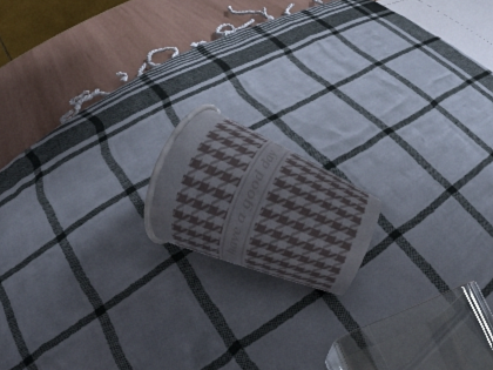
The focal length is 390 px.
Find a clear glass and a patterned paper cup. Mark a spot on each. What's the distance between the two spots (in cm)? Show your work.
Clear glass: pixel (434, 365), depth ≈ 12.1 cm
Patterned paper cup: pixel (206, 189), depth ≈ 15.8 cm
Difference in the image plane ≈ 10.6 cm
Depth difference = 15.8 − 12.1 = 3.7 cm
Total distance = √(difference in the image plane² + depth difference²) = √(10.6² + 3.7²) = 11.2 cm
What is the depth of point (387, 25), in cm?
33.6
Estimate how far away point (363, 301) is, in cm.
19.4
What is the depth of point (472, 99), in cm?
27.7
